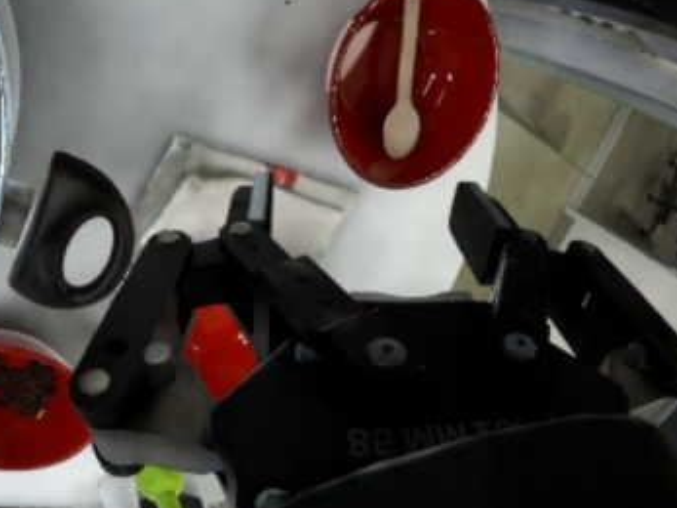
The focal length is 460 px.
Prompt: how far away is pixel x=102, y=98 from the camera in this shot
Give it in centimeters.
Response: 25cm

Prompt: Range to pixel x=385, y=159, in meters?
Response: 0.36m

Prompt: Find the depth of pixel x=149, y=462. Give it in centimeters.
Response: 8cm

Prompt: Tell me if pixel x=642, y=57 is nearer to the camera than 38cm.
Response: no

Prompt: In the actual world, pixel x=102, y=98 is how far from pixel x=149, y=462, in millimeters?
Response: 251mm

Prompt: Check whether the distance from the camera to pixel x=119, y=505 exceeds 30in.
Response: no

